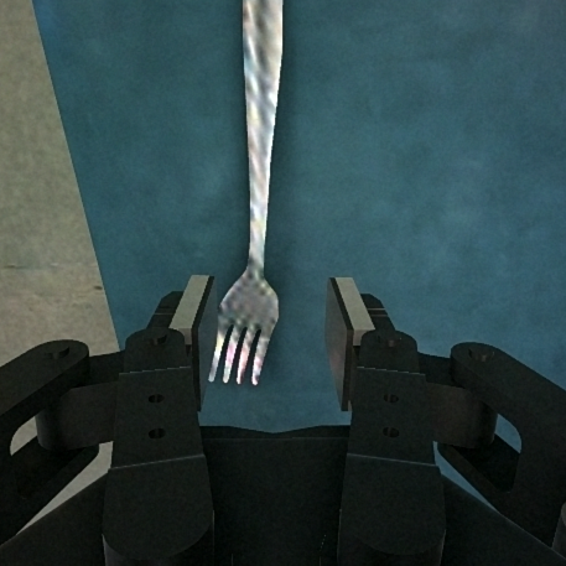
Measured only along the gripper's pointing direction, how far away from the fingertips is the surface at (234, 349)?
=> Around 78 millimeters
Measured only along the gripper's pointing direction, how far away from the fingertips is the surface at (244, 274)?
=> Around 74 millimeters
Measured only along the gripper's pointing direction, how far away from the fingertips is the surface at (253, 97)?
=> Around 76 millimeters
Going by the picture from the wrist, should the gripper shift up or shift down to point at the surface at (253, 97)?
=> Up
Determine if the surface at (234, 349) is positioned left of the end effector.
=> Yep
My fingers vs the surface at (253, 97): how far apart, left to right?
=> 6 millimeters left
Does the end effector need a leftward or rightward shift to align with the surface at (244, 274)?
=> Left
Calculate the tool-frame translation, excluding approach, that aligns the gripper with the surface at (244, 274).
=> 12 millimeters left and 15 millimeters down
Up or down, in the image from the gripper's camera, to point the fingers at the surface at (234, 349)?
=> Down
